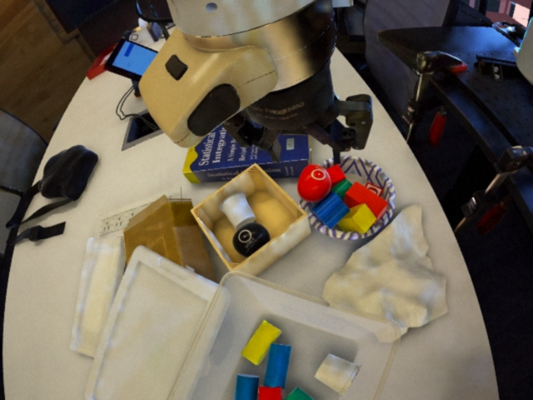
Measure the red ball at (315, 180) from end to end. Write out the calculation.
Real size ≈ 5.3 cm
Opposite edges: (300, 196), (326, 170)
Apparent size = √((326 - 300)² + (196 - 170)²) = 37 px
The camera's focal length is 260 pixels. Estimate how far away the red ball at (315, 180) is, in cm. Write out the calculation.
Distance = focal length · real size / apparent size = 260 · 5.3 / 37 = 37.2 cm
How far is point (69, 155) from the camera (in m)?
0.641
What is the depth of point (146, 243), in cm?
40.6
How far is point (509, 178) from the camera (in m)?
0.226
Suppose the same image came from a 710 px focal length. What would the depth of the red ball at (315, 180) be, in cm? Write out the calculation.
Distance = focal length · real size / apparent size = 710 · 5.3 / 37 = 101.7 cm
